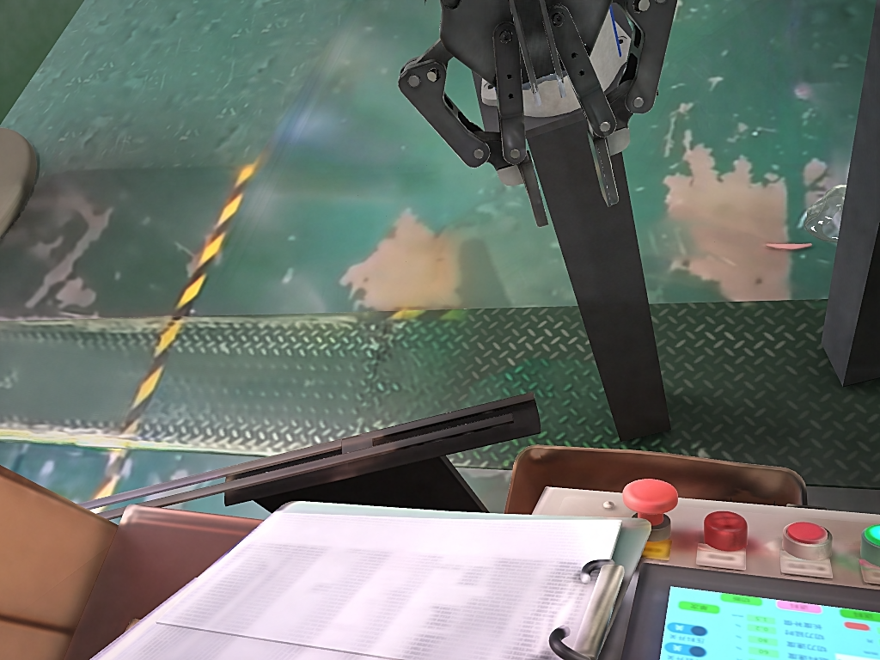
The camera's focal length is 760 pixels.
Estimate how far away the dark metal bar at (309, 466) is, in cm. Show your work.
Actual size ≈ 6.3 cm
Edge pixels: (305, 447), (314, 486)
Apparent size = √((314 − 305)² + (486 − 447)²) = 40 px
Distance = focal length × actual size / apparent size = 760 × 6.3 / 40 = 119.7 cm
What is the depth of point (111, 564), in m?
1.105
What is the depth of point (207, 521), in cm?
109.2
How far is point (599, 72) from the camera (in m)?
0.858
